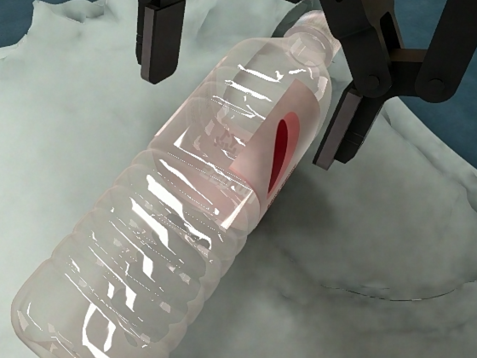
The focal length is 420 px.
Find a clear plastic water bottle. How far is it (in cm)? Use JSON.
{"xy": [140, 275], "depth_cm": 15.6}
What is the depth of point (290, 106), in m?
0.195
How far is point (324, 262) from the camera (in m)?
0.217
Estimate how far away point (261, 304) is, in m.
0.204
